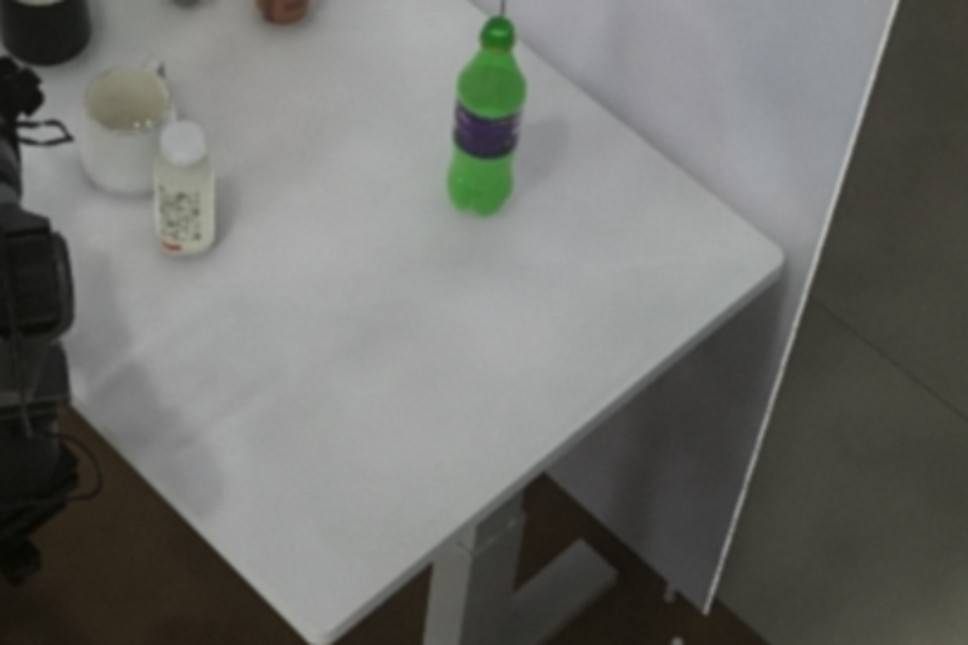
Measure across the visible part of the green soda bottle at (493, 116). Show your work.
Real size ≈ 6.1 cm
Edges: (454, 112), (522, 120)
Size in the image = √((522 − 454)² + (120 − 112)²) = 68 px
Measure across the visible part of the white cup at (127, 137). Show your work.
Real size ≈ 12.0 cm
Edges: (125, 194), (131, 67)
Size in the image = √((131 − 125)² + (194 − 67)²) = 127 px
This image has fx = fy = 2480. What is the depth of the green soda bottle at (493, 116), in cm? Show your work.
Depth = focal length × real size ÷ size in the image = 2480 × 6.1 ÷ 68 = 222.5 cm
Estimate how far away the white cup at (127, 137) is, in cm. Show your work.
Depth = focal length × real size ÷ size in the image = 2480 × 12.0 ÷ 127 = 234.3 cm
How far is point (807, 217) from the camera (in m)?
2.263
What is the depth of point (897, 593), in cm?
288.7
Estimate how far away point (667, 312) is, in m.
2.274
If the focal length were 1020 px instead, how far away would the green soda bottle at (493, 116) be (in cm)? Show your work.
Depth = focal length × real size ÷ size in the image = 1020 × 6.1 ÷ 68 = 91.5 cm
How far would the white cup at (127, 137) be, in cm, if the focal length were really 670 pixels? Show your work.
Depth = focal length × real size ÷ size in the image = 670 × 12.0 ÷ 127 = 63.3 cm
